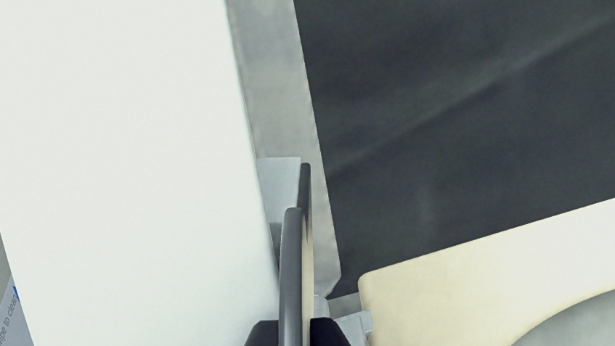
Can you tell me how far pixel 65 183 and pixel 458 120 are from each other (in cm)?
66.0

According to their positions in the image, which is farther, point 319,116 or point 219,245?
point 319,116

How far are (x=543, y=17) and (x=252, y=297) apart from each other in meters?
0.70

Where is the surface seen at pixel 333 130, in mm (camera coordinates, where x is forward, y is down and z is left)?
(681, -35, -22)

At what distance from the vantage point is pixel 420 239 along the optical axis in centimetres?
76.7

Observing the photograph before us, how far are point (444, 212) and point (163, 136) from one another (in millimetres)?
677

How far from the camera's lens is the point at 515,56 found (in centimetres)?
74.6

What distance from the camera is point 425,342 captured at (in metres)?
0.46

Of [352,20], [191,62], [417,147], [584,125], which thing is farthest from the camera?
[584,125]

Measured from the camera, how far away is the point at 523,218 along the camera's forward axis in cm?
79.6

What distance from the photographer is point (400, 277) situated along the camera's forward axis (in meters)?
0.50

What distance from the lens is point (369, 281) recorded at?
503 millimetres

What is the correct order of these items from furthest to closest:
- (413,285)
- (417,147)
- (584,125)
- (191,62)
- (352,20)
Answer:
(584,125)
(417,147)
(352,20)
(413,285)
(191,62)

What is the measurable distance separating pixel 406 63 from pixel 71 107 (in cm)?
60.8

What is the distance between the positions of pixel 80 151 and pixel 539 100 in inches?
27.97

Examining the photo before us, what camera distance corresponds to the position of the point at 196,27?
0.10 meters

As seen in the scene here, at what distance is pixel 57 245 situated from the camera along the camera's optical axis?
11.0 centimetres

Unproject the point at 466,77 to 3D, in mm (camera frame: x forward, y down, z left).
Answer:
(728, -85, -142)

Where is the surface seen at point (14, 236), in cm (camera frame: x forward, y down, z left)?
(11.1, 0.9, 4.0)

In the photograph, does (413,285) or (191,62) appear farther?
(413,285)

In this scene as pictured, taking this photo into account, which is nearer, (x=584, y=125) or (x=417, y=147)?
(x=417, y=147)

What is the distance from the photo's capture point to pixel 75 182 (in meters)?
0.11
